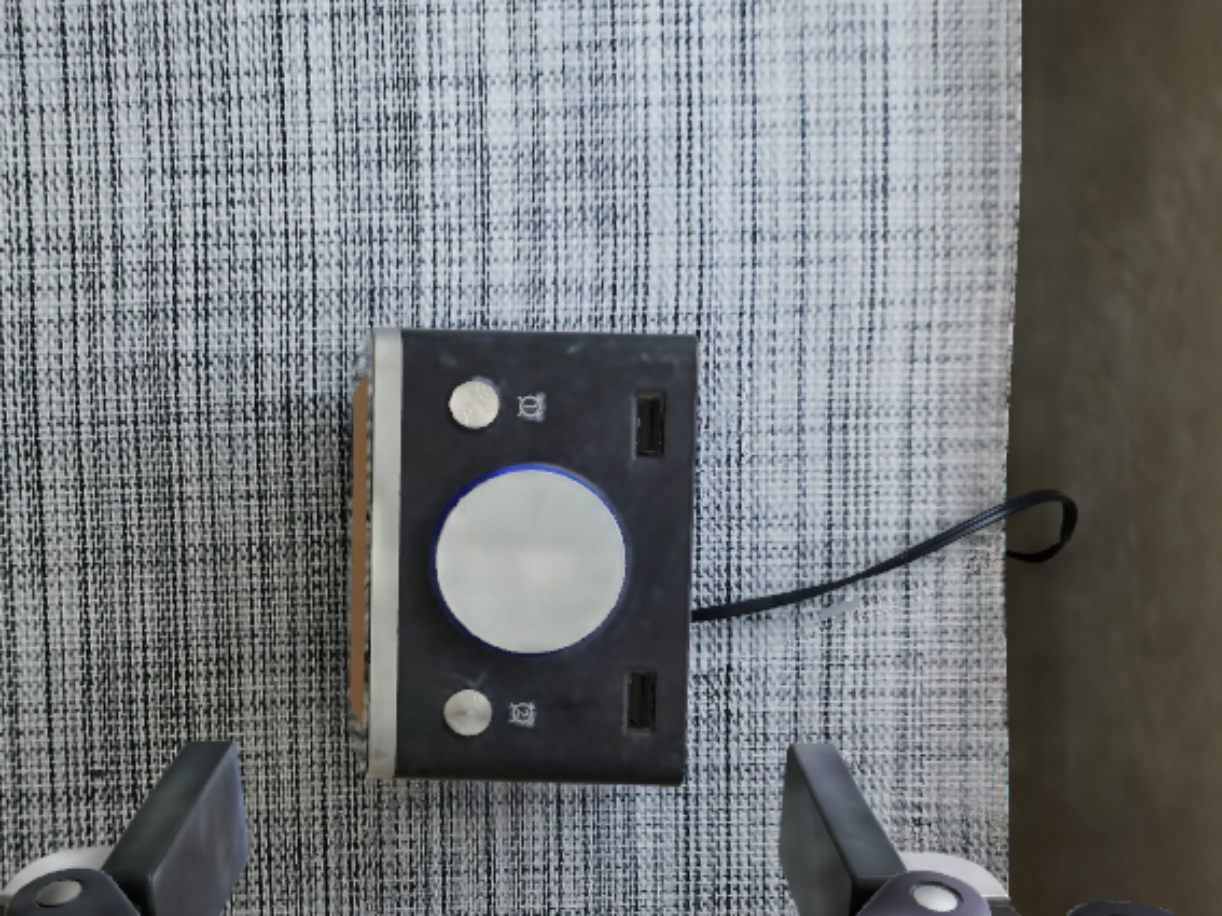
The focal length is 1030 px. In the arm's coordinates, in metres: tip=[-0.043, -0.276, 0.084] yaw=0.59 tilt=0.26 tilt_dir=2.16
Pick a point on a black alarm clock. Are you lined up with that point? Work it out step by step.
Black alarm clock: at (470, 529)
Where the gripper would land: (519, 705)
Gap right in the image ≈ -0.011 m
Gap up in the image ≈ 0.037 m
Image right, in the arm's axes = (cos(yaw), sin(yaw)) = (cos(0.59), sin(0.59)) = (0.831, 0.556)
Image up, in the arm's axes = (-sin(yaw), cos(yaw)) = (-0.556, 0.831)
Move = gap right * image right + gap up * image up = -0.011 * (0.831, 0.556) + 0.037 * (-0.556, 0.831) = (-0.030, 0.025) m
New position = tip + move = (-0.043, -0.276) + (-0.030, 0.025) = (-0.073, -0.251) m
Length of the move = sqrt((-0.030)^2 + 0.025^2) = 0.039 m
Lined up (within 0.02 m)? 0.039 >= 0.02, so no
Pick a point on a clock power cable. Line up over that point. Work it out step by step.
Clock power cable: at (716, 613)
Where the gripper would land: (519, 705)
Gap right in the image ≈ 0.051 m
Gap up in the image ≈ 0.014 m
Image right, in the arm's axes = (cos(yaw), sin(yaw)) = (cos(0.59), sin(0.59)) = (0.831, 0.556)
Image up, in the arm's axes = (-sin(yaw), cos(yaw)) = (-0.556, 0.831)
Move = gap right * image right + gap up * image up = 0.051 * (0.831, 0.556) + 0.014 * (-0.556, 0.831) = (0.035, 0.040) m
New position = tip + move = (-0.043, -0.276) + (0.035, 0.040) = (-0.008, -0.236) m
Length of the move = sqrt(0.035^2 + 0.040^2) = 0.053 m
Already lined up (within 0.02 m)? 0.053 >= 0.02, so no
